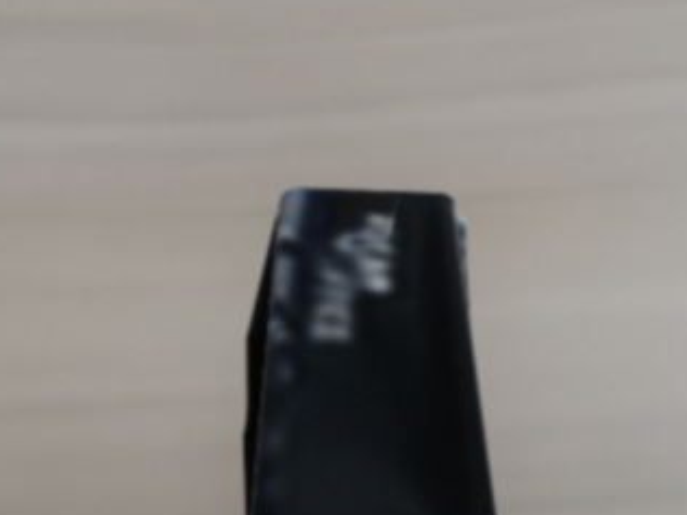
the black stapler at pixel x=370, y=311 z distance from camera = 129 mm
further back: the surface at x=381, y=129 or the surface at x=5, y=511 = the surface at x=381, y=129
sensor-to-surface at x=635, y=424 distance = 212 mm
